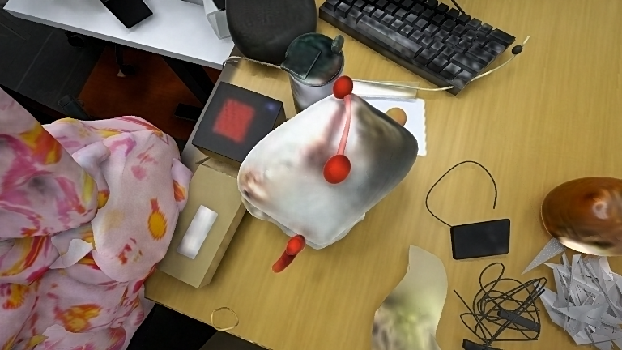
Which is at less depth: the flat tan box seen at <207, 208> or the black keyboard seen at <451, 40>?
The flat tan box is in front.

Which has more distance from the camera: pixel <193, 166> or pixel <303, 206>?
Pixel <193, 166>, it's more distant.

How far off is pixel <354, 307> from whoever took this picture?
Roughly 36.7 centimeters from the viewpoint.

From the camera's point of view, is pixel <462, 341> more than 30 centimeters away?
Yes

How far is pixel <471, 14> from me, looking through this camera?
Depth: 48.9 centimeters.

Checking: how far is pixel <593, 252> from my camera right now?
33.5 centimeters or so.

